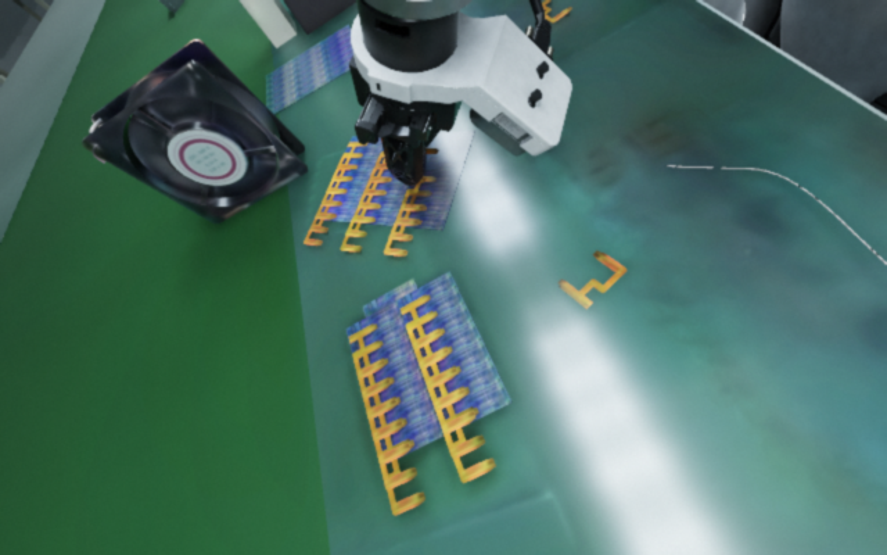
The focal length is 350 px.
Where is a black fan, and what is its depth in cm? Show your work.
Position in the image: (178, 140)
Endpoints: (153, 188), (252, 91)
Size in the image = √((252 - 153)² + (188 - 91)²) = 139 px
Real size ≈ 13.0 cm
Distance = focal length · real size / size in the image = 350 · 13.0 / 139 = 32.7 cm
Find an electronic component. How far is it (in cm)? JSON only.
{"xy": [361, 167], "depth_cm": 33.2}
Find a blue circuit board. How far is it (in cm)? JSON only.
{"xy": [300, 72], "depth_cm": 44.9}
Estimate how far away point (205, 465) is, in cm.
26.2
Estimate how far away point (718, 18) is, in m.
0.260
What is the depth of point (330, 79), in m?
0.416
